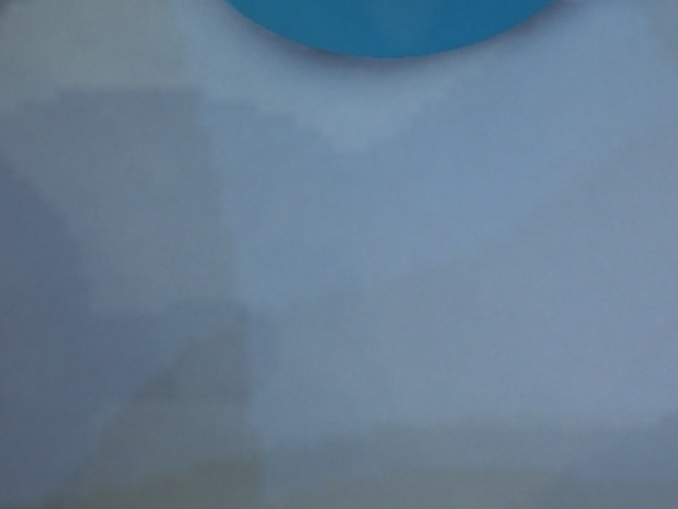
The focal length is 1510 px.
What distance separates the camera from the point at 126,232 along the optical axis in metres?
0.294

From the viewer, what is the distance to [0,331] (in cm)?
29.0

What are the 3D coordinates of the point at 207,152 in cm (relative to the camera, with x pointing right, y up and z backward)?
(-2.6, 2.0, -29.8)

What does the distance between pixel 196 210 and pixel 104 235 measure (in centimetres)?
1.8

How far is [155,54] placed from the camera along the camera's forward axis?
307mm

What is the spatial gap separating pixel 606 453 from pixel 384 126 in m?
0.077

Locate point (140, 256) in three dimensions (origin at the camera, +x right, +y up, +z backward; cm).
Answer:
(-3.8, 0.0, -29.2)

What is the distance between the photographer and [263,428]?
0.279 m

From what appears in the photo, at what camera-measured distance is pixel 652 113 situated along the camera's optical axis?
294 millimetres

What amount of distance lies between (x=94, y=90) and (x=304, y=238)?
0.054m

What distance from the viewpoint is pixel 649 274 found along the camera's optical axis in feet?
0.928

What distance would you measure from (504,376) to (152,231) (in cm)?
7.4

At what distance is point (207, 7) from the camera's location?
309mm

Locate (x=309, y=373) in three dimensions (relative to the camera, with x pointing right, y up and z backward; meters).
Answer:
(-0.005, -0.022, -0.282)

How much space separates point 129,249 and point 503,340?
0.074 m

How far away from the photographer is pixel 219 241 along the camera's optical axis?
0.292 m

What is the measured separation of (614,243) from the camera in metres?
0.286
